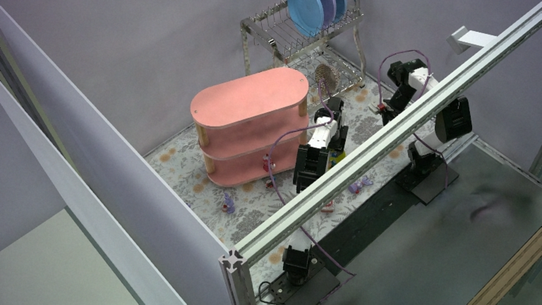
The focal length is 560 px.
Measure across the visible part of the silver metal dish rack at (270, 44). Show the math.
Physical size ≈ 47.0 cm
Opposite edges: (242, 48), (362, 48)
Size in pixels = 362 − 242 = 120 px
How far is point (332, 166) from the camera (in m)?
2.094
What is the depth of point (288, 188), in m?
2.055
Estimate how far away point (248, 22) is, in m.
1.982
